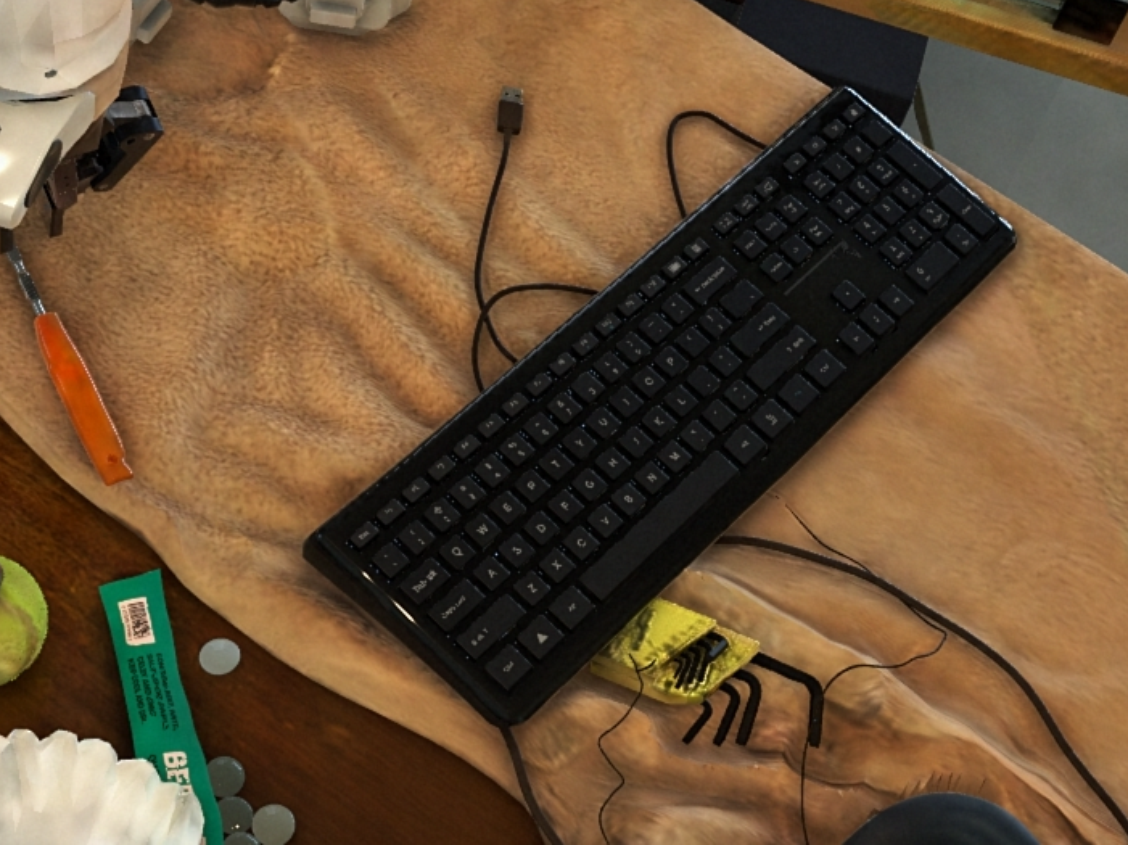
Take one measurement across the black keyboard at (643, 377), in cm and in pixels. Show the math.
Real size ≈ 13.9 cm
Edges: (578, 309), (759, 498)
Size in the image = √((759 − 578)² + (498 − 309)²) = 262 px
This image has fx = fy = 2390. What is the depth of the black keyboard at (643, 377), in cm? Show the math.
Depth = focal length × real size ÷ size in the image = 2390 × 13.9 ÷ 262 = 126.8 cm
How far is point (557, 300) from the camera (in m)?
1.30
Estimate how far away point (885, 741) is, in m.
1.18
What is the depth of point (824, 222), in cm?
133.3
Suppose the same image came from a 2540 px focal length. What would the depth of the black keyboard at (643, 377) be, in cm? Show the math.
Depth = focal length × real size ÷ size in the image = 2540 × 13.9 ÷ 262 = 134.8 cm
